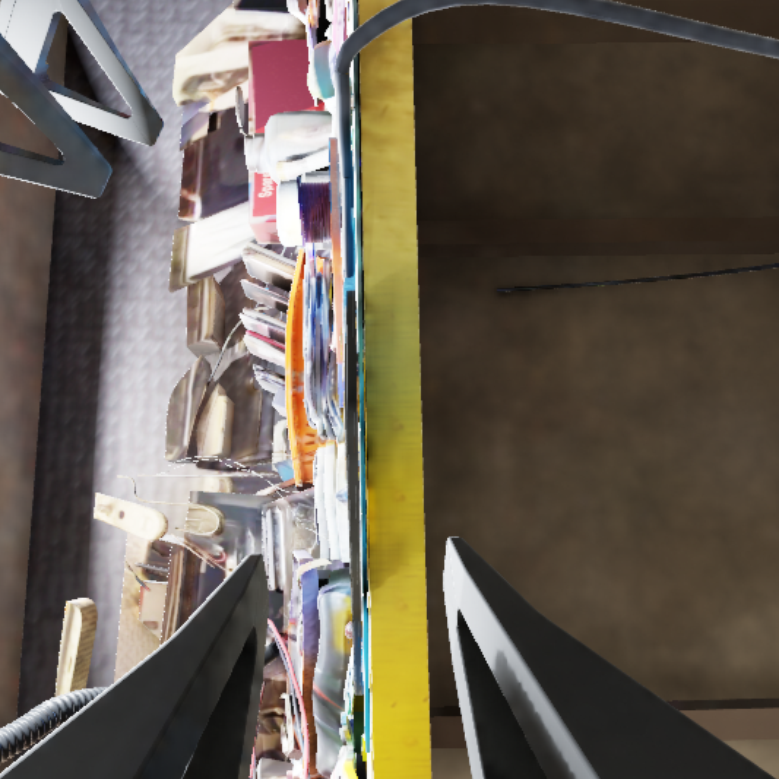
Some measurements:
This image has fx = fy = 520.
Q: Is the gripper lined up with pixel [402, 10] to within 5 centimetres?
[1] Yes [2] No
A: 2
Q: lateral offset of the black cable at [563, 0] from the end effector's fingertips.
[1] 7.2 centimetres to the right [2] 7.2 centimetres to the left
A: 1
Q: How far forward along the gripper's pointing direction does the black cable at [563, 0] sit relative to the gripper's fingertips?
[1] 64.8 centimetres [2] 6.8 centimetres [3] 30.6 centimetres [4] 14.4 centimetres
A: 4
